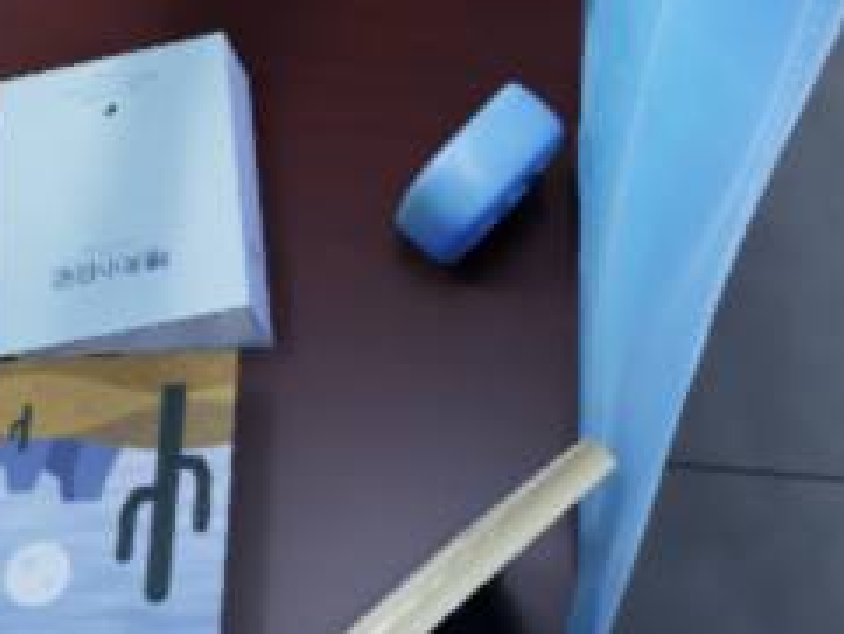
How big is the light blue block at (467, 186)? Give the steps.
Real size ≈ 10.1 cm
Edges: (413, 241), (545, 109)
Apparent size = √((545 − 413)² + (241 − 109)²) = 187 px
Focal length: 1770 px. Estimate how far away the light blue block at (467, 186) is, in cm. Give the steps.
Depth = focal length × real size ÷ apparent size = 1770 × 10.1 ÷ 187 = 95.6 cm
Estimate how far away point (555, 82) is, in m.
1.062
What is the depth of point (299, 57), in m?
1.069
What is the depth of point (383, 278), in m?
0.977
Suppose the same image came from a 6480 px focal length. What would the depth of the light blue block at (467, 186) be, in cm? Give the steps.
Depth = focal length × real size ÷ apparent size = 6480 × 10.1 ÷ 187 = 350.0 cm
